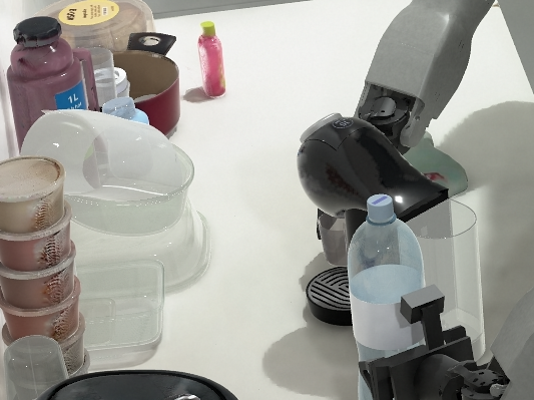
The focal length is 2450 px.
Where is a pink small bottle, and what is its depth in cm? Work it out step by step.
Position in the image: (216, 73)
Opposite edges: (208, 38), (215, 97)
Size in pixels = √((215 − 208)² + (97 − 38)²) = 59 px
Physical size ≈ 9.0 cm
Depth = focal length × physical size ÷ size in pixels = 2450 × 9.0 ÷ 59 = 373.7 cm
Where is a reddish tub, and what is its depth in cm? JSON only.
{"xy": [18, 250], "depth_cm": 267.5}
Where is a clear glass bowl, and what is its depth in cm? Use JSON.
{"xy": [125, 214], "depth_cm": 307.3}
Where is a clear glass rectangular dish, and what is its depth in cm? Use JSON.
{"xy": [146, 291], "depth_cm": 307.9}
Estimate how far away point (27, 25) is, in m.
3.213
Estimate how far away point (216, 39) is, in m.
3.536
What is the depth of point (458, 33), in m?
3.191
